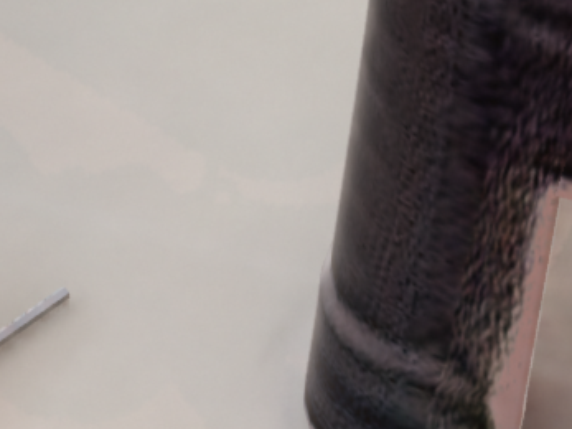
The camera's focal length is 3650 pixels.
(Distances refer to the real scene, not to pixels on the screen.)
the spot at pixel column 86, row 121 to the spot at pixel column 139, row 311 straight line = 3.3 inches
depth reading for the spot at pixel column 127, row 109 = 42.5 inches
the spot at pixel column 139, row 311 depth value = 39.9 inches
the spot at pixel column 86, row 121 distance from lens = 42.3 inches
distance between the spot at pixel column 145, row 144 and the spot at pixel column 127, row 109 = 0.7 inches
